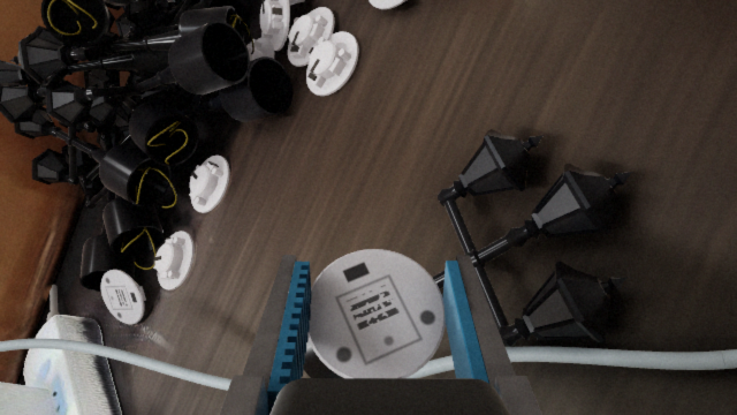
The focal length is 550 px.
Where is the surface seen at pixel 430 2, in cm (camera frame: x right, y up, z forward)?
(3.1, 10.3, 27.8)

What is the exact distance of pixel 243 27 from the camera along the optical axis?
38.3 centimetres

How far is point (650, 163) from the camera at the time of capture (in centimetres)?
18.9

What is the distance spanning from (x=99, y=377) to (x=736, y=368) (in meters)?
0.35

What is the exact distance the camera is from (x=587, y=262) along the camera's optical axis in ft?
0.63

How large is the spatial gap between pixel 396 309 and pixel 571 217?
0.07m

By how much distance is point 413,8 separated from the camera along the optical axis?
0.28 m

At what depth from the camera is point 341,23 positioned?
0.32 m

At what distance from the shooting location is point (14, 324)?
1.403ft

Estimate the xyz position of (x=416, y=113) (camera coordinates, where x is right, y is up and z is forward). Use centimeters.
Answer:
(2.3, 4.5, 26.3)

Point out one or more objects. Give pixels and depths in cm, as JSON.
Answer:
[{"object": "white cord", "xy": [534, 353], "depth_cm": 18.2}, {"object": "round white disc", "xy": [388, 301], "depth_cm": 15.2}, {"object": "loose white lid", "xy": [327, 67], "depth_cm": 30.0}, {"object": "black lamp", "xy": [567, 316], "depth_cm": 17.0}]

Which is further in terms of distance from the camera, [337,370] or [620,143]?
[620,143]

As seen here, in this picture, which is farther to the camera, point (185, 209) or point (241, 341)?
point (185, 209)

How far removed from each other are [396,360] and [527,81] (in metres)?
0.14

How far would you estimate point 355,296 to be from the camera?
15.3 centimetres

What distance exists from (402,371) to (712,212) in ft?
0.37

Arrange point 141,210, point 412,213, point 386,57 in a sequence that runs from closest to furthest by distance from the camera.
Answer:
1. point 412,213
2. point 386,57
3. point 141,210

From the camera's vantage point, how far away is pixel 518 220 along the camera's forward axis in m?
0.21
